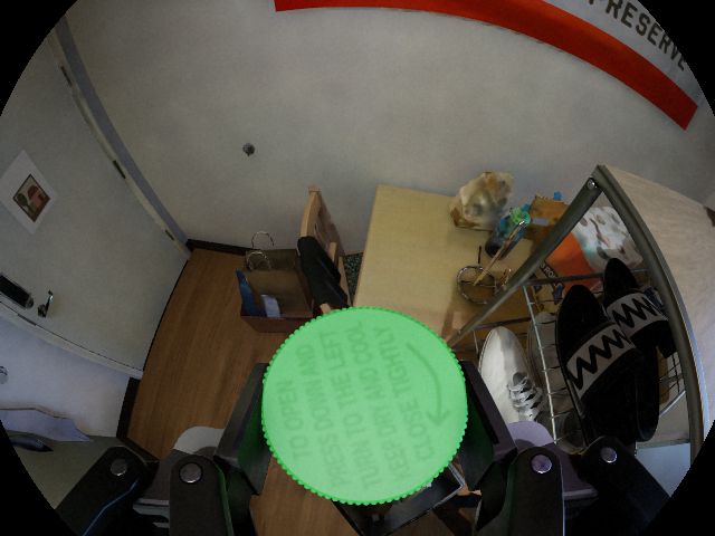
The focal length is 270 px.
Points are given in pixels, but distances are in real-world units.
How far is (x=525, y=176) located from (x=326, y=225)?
0.779 m

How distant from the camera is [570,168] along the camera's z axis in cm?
70.5

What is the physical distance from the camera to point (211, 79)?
671 millimetres

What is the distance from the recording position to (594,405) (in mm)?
208

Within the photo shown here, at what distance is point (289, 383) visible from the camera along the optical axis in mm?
66

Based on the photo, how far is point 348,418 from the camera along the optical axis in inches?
2.43

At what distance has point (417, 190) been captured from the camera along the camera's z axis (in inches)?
38.93

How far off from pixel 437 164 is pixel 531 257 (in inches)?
27.90

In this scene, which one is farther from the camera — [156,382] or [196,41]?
[156,382]

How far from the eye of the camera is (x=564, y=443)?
0.286m

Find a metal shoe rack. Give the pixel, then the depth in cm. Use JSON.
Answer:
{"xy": [646, 208], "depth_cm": 12.4}

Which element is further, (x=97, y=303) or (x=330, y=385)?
(x=97, y=303)

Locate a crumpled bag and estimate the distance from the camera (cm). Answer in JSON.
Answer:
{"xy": [464, 209], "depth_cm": 83.6}

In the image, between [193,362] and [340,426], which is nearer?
[340,426]

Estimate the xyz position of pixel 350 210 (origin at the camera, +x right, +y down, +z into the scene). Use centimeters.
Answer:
(-3.3, -25.8, 117.9)

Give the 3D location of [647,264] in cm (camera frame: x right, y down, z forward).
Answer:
(20.6, -0.3, 10.9)

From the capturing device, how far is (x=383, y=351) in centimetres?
7.2

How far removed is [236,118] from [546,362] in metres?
1.172

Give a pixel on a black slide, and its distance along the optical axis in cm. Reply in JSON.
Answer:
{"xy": [599, 343], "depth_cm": 21.8}

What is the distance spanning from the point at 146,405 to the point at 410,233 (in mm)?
1844
